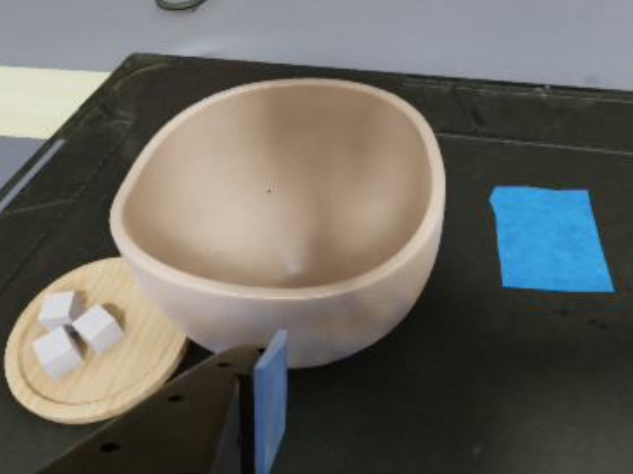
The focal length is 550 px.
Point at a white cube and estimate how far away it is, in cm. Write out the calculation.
Location: (100, 323)
Opposite edges: (84, 312), (112, 345)
Apparent size = √((112 - 84)² + (345 - 312)²) = 43 px
True size ≈ 1.4 cm
Distance from the camera = focal length · true size / apparent size = 550 · 1.4 / 43 = 17.9 cm
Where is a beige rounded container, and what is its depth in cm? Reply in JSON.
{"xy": [305, 234], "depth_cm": 18.6}
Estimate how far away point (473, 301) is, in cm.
18.1
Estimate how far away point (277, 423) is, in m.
0.07
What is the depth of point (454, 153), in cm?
23.2
